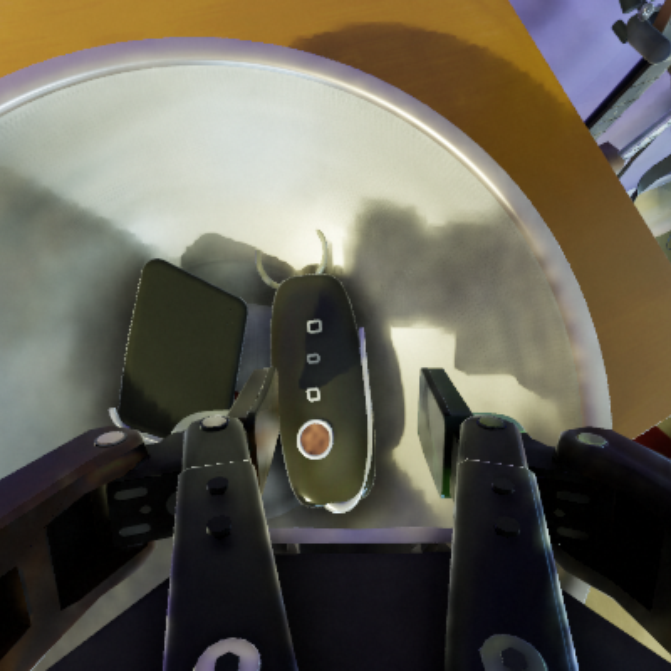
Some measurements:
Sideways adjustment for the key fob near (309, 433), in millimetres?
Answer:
left: 13
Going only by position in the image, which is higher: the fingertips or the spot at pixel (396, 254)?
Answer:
the spot at pixel (396, 254)
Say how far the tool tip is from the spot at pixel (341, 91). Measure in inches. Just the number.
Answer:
3.7
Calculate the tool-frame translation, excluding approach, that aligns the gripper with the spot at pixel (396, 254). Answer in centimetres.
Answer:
right: 2.0, up: 3.9
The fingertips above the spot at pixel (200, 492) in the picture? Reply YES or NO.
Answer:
YES
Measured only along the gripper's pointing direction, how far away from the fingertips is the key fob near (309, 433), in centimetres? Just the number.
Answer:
0.9
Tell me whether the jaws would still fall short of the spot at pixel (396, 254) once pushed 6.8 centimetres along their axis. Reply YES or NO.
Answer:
NO
